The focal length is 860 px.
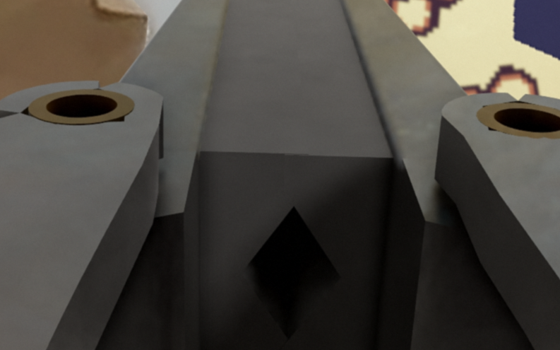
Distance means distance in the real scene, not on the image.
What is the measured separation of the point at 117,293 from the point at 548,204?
2.0cm

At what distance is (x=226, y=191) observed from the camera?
0.199 ft

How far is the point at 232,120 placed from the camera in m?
0.065

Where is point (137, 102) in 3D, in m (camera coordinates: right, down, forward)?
(-0.008, -0.004, 0.050)

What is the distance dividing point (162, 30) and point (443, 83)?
0.030 meters

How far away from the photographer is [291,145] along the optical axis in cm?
6.1

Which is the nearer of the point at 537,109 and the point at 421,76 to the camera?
the point at 537,109

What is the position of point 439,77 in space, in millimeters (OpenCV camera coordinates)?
(14, -8, 75)

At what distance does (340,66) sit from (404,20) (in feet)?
0.503

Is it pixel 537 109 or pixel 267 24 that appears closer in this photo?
pixel 537 109

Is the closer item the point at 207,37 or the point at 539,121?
the point at 539,121

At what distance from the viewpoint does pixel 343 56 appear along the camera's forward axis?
8.3 centimetres

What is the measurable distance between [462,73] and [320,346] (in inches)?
6.78

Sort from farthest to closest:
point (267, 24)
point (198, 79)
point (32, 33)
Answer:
point (32, 33), point (267, 24), point (198, 79)

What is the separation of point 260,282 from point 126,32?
0.521 ft

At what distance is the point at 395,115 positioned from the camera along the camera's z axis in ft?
0.214

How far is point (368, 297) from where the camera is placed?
64 mm

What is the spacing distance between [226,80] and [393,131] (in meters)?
0.018

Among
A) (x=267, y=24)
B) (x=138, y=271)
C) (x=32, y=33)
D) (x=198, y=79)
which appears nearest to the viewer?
(x=138, y=271)

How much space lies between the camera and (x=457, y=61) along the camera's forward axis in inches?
8.97

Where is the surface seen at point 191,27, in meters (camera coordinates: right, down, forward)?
(-0.009, -0.015, 0.087)

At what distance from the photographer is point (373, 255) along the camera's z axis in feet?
0.206

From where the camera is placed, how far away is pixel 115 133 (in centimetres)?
4.6
